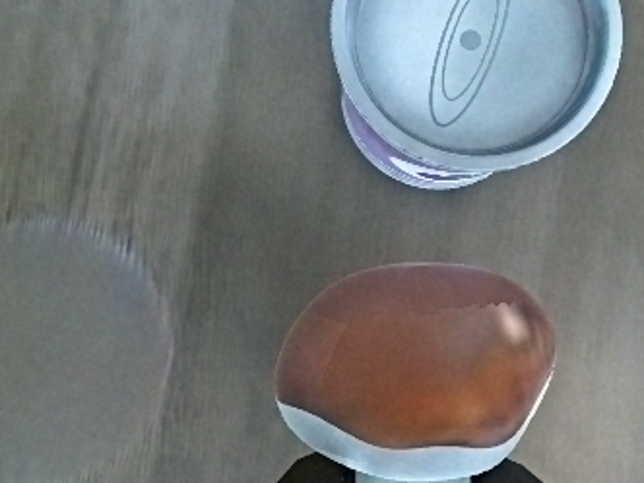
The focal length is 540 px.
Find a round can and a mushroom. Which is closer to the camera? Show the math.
Round can: at (437, 16), depth ≈ 12.3 cm
Mushroom: at (394, 398), depth ≈ 8.3 cm
Compare the depths: 8.3 < 12.3
Closer to the camera: mushroom
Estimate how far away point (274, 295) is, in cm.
17.1
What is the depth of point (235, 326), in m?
0.17
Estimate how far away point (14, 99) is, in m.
0.17
